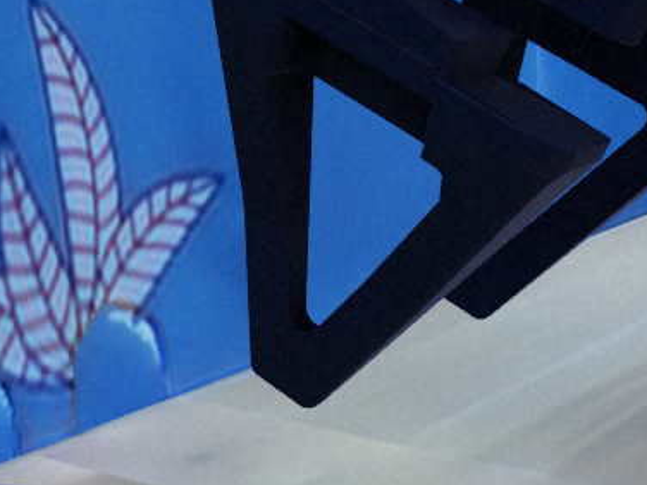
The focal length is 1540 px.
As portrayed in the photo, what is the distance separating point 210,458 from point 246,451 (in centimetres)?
1.3

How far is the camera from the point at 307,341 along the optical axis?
272mm

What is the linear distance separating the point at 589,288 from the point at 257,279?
471 mm

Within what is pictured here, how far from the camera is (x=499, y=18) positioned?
1.082 ft

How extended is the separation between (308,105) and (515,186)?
5.0cm

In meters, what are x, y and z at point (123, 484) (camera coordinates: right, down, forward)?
(-0.061, 0.074, 0.467)

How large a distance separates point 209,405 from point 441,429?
8.5cm

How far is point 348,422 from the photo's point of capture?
527mm

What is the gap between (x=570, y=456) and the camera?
0.492m

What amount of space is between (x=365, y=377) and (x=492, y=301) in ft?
0.802

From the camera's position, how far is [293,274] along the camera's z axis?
0.272 meters

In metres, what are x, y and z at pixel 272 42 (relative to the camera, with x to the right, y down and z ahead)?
(-0.008, -0.032, 0.247)

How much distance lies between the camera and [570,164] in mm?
228

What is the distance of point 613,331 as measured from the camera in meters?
0.647

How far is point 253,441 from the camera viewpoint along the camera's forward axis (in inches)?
19.95

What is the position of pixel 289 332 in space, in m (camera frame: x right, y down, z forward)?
(-0.006, 0.016, 0.274)

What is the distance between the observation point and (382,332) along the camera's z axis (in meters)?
0.262

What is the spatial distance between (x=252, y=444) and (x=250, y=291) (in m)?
0.234

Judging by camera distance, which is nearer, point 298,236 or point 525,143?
point 525,143
